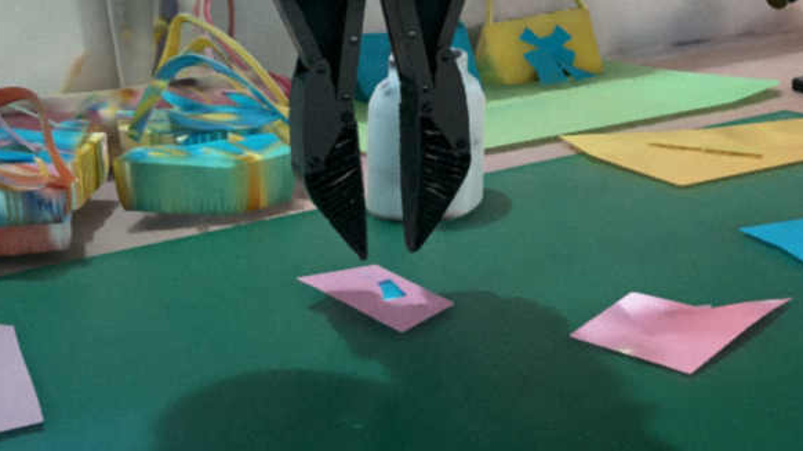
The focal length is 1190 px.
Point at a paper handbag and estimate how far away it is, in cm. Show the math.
Pixel: (221, 182)
Opposite edges: (199, 143), (211, 215)
Span in the image = √((211 − 199)² + (215 − 143)²) = 73 px
Actual span ≈ 4.5 cm
Distance = focal length × actual span / span in the image = 1190 × 4.5 / 73 = 73.4 cm
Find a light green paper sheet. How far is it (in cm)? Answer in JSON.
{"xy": [588, 102], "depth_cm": 96.0}
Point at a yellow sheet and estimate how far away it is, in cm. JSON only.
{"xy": [642, 153], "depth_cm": 80.5}
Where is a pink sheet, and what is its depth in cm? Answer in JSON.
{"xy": [646, 323], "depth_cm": 52.6}
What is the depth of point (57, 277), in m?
0.616
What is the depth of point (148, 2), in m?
0.824
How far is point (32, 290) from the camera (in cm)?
59.9
